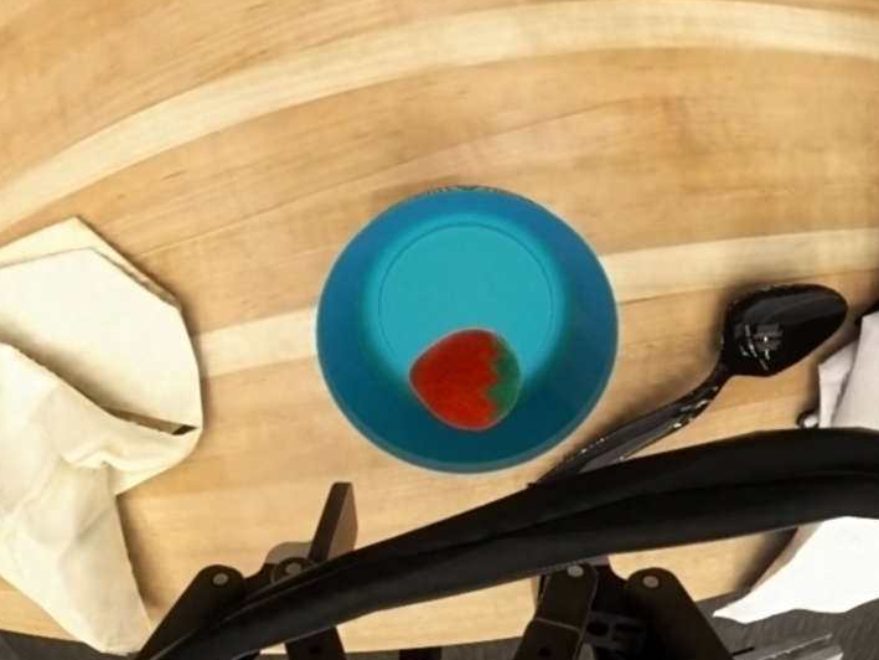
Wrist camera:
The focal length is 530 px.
Q1. What's the range from the camera to the black spoon seen at (771, 323)?
a. 106.8 cm
b. 53.1 cm
c. 214.8 cm
d. 26.4 cm
A1. d.

Q2. I'm wondering whether the red toy strawberry seen at (458, 376) is less wide than 6 cm.
a. Yes
b. No
A2. a.

Q3. From the cream cloth seen at (36, 468), how far is the black spoon seen at (771, 323)?
a. 45.3 cm
b. 92.1 cm
A3. a.

Q4. Looking at this photo, what's the depth of the red toy strawberry seen at (458, 376)?
a. 46.1 cm
b. 9.6 cm
c. 21.1 cm
A4. c.

Q5. Depth of the cream cloth seen at (36, 468) from the viewer?
a. 12.3 cm
b. 25.4 cm
A5. b.

